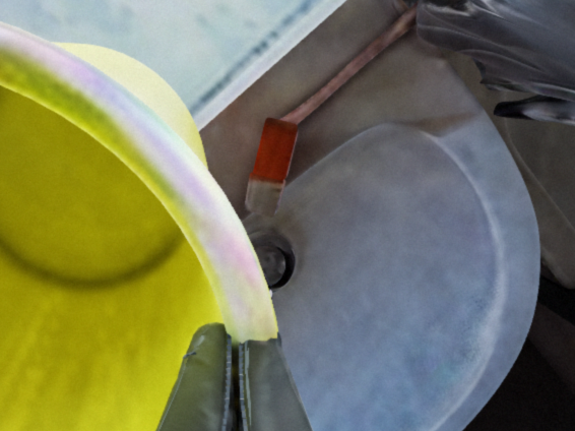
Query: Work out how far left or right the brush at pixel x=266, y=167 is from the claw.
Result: 3.0 cm right.
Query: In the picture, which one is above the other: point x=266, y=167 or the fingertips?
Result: Point x=266, y=167.
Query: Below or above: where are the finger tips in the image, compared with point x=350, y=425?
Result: Above.
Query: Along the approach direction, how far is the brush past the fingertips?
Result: 36.5 cm.
